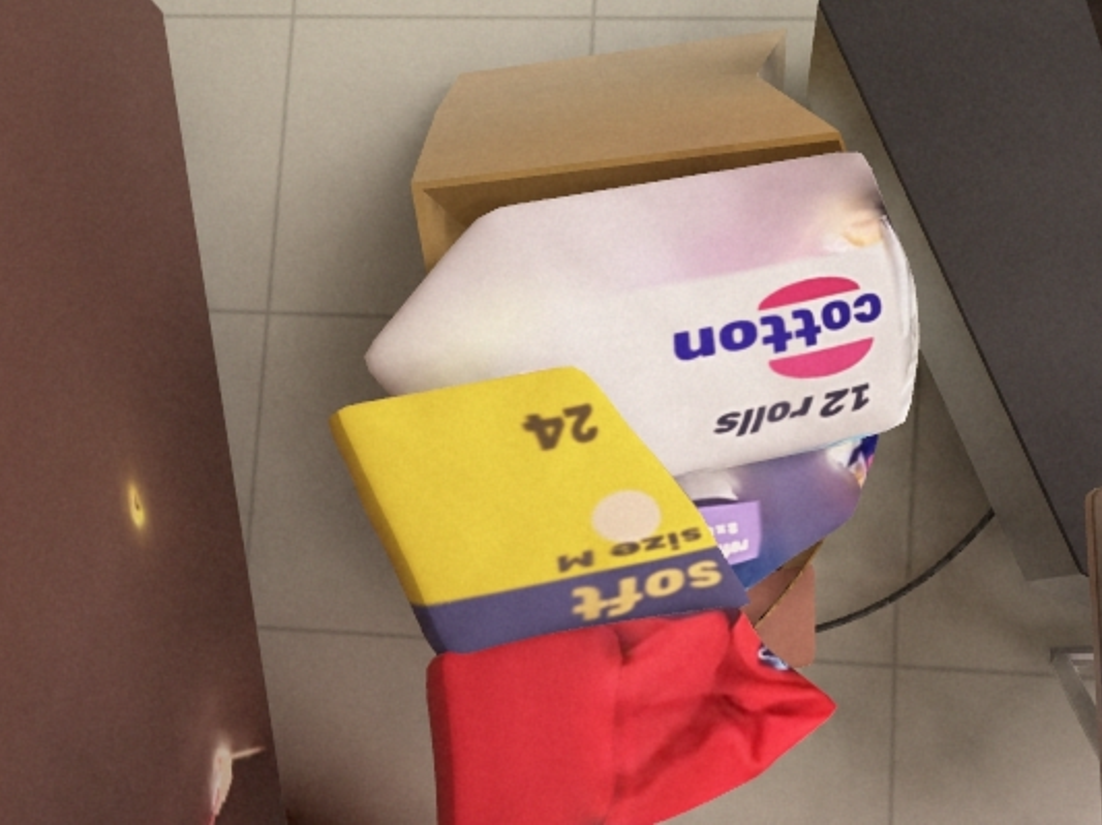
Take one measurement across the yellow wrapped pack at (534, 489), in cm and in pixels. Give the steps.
Actual span ≈ 15.0 cm
Opposite edges: (514, 374), (560, 630)
Span in pixels = √((560 - 514)² + (630 - 374)²) = 260 px
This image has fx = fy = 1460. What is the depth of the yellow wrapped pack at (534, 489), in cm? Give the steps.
Distance from the camera = focal length · actual span / span in pixels = 1460 · 15.0 / 260 = 84.2 cm
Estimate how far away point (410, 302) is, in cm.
96.7
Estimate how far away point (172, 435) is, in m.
1.27
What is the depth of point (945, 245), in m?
1.11
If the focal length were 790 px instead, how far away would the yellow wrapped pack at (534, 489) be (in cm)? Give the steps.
Distance from the camera = focal length · actual span / span in pixels = 790 · 15.0 / 260 = 45.6 cm
